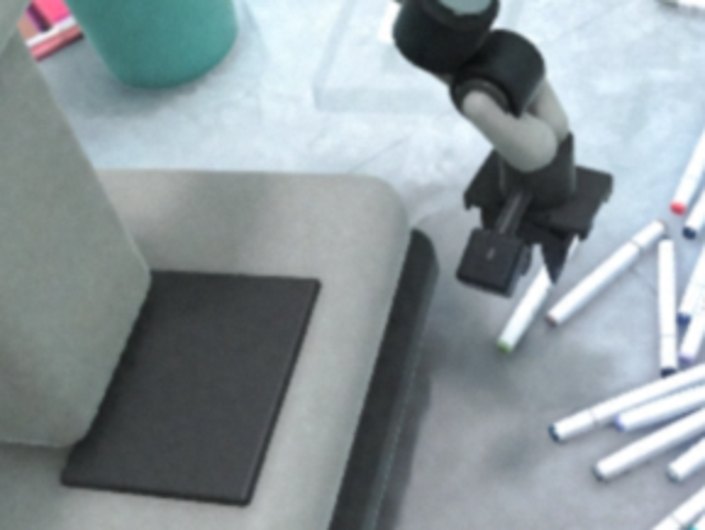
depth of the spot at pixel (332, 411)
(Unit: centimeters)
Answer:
94.5 centimetres.
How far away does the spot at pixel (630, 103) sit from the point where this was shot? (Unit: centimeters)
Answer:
133.6 centimetres.
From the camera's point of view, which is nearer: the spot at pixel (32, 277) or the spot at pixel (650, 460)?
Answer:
The spot at pixel (32, 277).
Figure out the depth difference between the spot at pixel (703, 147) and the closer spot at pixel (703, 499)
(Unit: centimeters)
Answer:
23.7 centimetres.
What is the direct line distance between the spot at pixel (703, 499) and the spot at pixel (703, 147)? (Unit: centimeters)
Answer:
38.7 centimetres.
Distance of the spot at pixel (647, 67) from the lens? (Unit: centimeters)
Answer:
136.5 centimetres.
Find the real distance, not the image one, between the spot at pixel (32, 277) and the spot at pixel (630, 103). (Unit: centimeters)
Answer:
71.8 centimetres.
